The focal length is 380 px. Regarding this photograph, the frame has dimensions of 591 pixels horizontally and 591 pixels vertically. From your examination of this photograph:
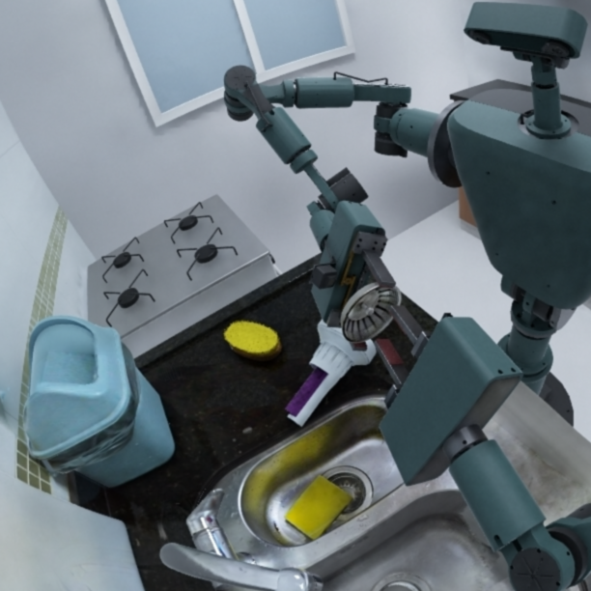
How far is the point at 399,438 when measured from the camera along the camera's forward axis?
33.5 centimetres

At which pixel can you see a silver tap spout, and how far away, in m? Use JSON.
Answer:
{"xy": [208, 542], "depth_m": 0.444}

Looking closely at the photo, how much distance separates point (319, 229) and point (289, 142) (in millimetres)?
166

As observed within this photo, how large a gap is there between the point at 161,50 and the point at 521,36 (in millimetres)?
1383

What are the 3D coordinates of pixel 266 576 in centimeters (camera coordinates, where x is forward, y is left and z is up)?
(22.1, 2.3, -20.3)

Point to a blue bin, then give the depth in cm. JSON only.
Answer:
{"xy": [68, 377], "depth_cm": 49.8}

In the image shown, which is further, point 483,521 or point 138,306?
point 138,306

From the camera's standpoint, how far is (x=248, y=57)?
1.38 metres

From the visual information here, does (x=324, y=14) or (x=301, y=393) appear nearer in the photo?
(x=301, y=393)

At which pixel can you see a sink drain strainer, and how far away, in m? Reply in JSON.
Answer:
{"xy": [359, 312], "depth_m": 0.437}

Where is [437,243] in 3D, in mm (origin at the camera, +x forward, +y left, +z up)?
(2211, -881, 317)

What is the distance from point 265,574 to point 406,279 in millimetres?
1981

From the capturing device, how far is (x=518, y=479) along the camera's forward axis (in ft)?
0.74

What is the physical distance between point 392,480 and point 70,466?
577 millimetres

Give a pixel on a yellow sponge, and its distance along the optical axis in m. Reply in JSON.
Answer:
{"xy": [333, 503], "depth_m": 0.639}

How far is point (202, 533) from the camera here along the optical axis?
45.5 cm

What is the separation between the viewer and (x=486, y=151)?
44.8cm

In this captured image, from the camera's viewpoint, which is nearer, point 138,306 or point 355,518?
point 355,518

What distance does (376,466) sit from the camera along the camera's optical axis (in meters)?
0.69

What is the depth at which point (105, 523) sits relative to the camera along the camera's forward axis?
0.51m

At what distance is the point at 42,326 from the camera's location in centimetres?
57.4

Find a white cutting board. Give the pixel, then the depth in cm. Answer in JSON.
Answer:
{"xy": [47, 575], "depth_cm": 32.6}
